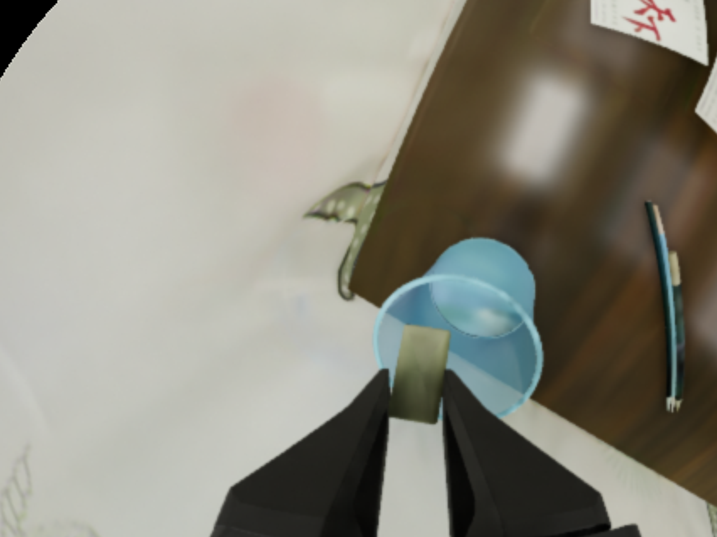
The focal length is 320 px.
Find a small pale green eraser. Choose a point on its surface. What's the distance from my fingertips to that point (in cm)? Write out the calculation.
Where the fingertips would meet: at (416, 381), depth ≈ 11.6 cm
Small pale green eraser: at (424, 369), depth ≈ 11.5 cm
Forward = object depth − fingertip depth = 11.5 − 11.6 = -0.1 cm
Right of the fingertips ≈ 0.3 cm
Down from the fingertips ≈ -0.5 cm
Distance = √(forward² + right² + down²) = √((-0.1)² + 0.3² + (-0.5)²) = 0.6 cm
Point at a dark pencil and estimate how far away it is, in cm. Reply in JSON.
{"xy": [670, 258], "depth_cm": 16.0}
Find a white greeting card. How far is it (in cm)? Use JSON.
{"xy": [611, 21], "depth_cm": 11.1}
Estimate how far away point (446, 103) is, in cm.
18.5
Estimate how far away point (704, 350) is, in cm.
17.4
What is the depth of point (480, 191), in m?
0.20
